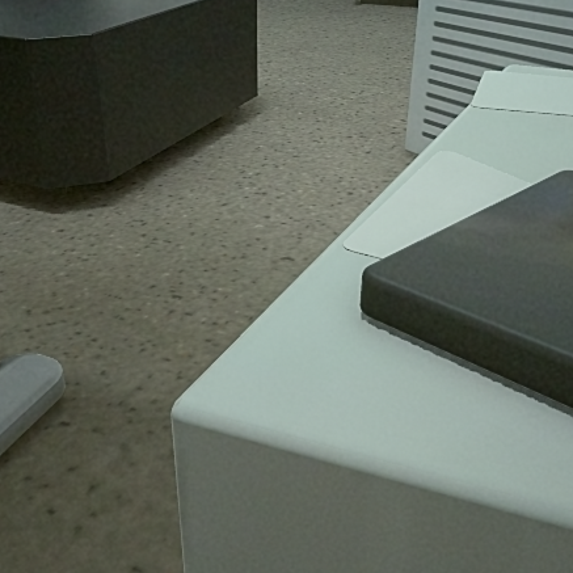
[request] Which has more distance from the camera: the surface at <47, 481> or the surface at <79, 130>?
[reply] surface at <79, 130>
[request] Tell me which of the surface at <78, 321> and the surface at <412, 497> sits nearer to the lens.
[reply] surface at <412, 497>
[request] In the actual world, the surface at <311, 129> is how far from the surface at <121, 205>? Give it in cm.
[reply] 45.7
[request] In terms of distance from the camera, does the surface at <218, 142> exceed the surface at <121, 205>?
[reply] Yes
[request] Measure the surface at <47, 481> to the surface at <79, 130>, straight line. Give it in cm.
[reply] 55.8
